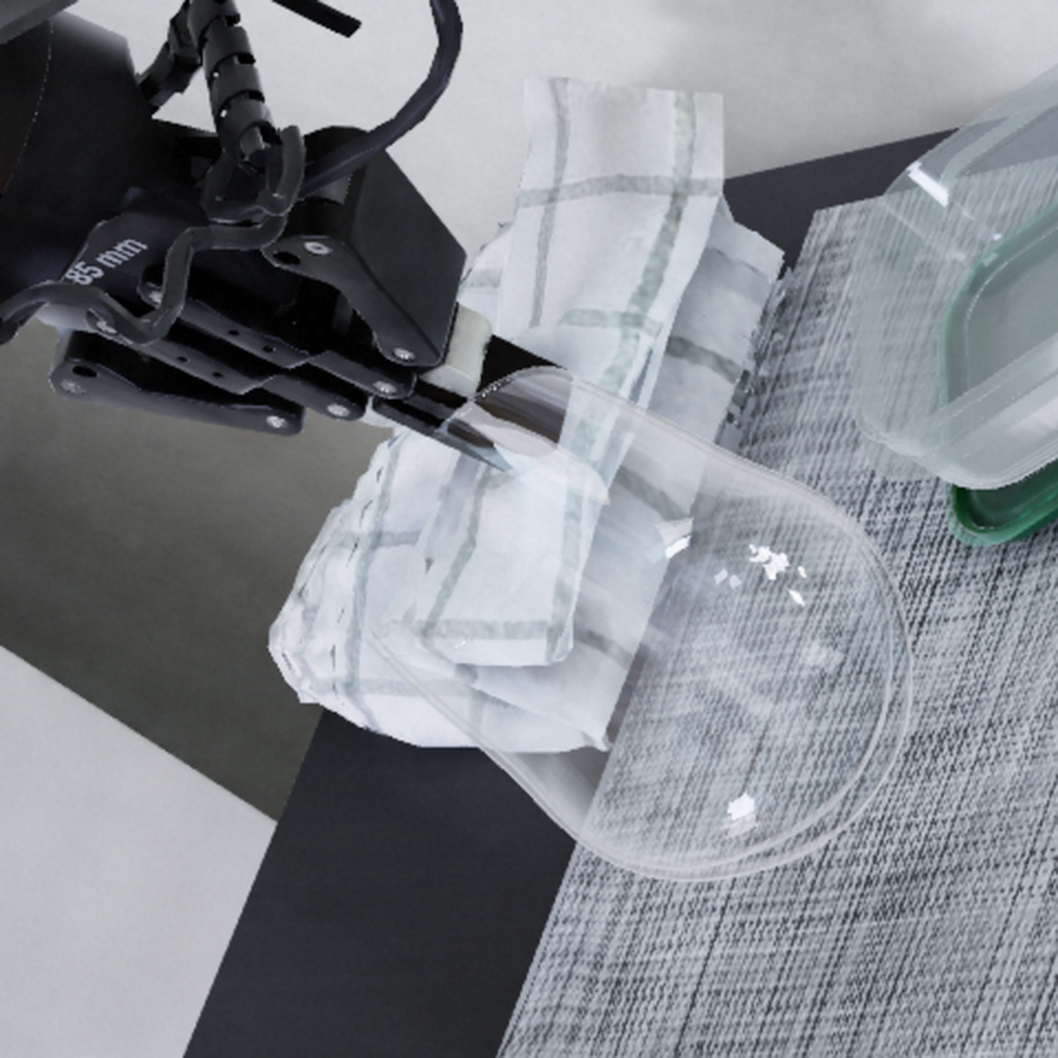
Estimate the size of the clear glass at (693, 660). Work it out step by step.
Physical size ≈ 12.1 cm
Opposite edges: (441, 426), (859, 814)
Size in pixels = √((859 − 441)² + (814 − 426)²) = 570 px
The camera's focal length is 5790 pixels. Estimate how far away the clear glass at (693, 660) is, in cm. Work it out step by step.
Distance = focal length × physical size ÷ size in pixels = 5790 × 12.1 ÷ 570 = 122.9 cm
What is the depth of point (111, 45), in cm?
123.3
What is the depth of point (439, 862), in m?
1.354
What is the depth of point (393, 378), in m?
1.268
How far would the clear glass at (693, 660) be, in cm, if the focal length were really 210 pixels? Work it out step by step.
Distance = focal length × physical size ÷ size in pixels = 210 × 12.1 ÷ 570 = 4.5 cm
